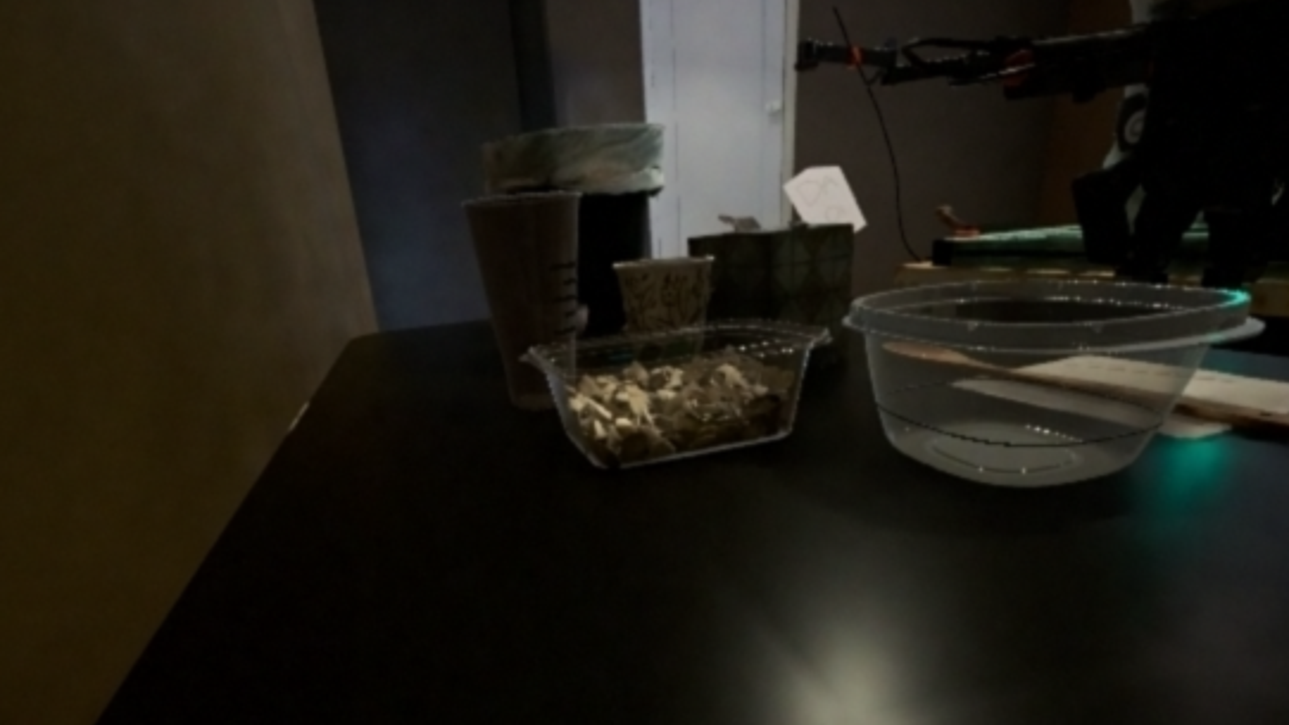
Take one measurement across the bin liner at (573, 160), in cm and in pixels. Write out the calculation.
Physical span ≈ 26.4 cm
Endpoints: (482, 160), (662, 160)
Span in pixels = 662 - 482 = 180 px
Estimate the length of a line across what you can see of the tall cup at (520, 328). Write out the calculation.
Physical span ≈ 17.2 cm
Endpoints: (520, 195), (520, 408)
Span in pixels = 408 - 195 = 213 px
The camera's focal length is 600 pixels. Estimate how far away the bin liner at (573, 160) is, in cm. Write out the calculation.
Depth = focal length * physical span / span in pixels = 600 * 26.4 / 180 = 88.0 cm
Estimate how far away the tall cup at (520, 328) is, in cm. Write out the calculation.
Depth = focal length * physical span / span in pixels = 600 * 17.2 / 213 = 48.5 cm
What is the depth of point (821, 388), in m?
0.519
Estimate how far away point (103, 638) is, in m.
0.232
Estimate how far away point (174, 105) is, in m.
0.409
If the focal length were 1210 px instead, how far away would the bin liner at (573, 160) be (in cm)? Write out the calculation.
Depth = focal length * physical span / span in pixels = 1210 * 26.4 / 180 = 177.5 cm
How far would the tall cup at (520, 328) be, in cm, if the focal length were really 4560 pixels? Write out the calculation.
Depth = focal length * physical span / span in pixels = 4560 * 17.2 / 213 = 368.2 cm
